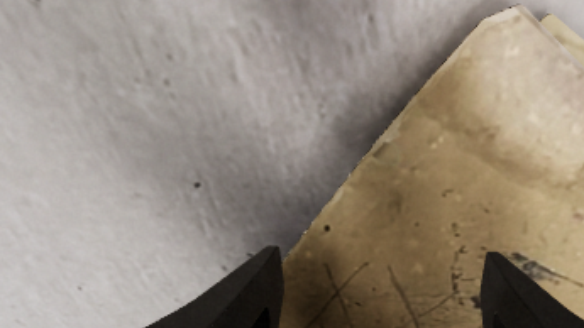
Looking at point 368,296 and point 486,153, what sits nearer the lens is point 486,153.
Looking at point 205,327 and point 70,4, what sits nearer the lens is point 205,327.
The distance between the lens and point 395,174 is 15.9cm.
The distance from the camera to point 405,156 is 15.5cm.
Measured from the camera, point 214,9 is 16.7cm away.
